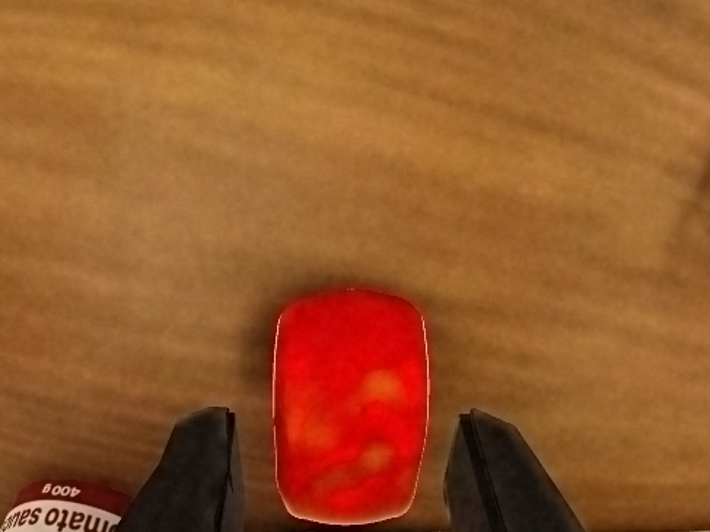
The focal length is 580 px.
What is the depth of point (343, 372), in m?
0.10
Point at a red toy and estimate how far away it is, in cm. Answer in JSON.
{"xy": [353, 338], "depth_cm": 10.1}
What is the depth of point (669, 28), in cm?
8.9
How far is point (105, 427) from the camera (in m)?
0.14
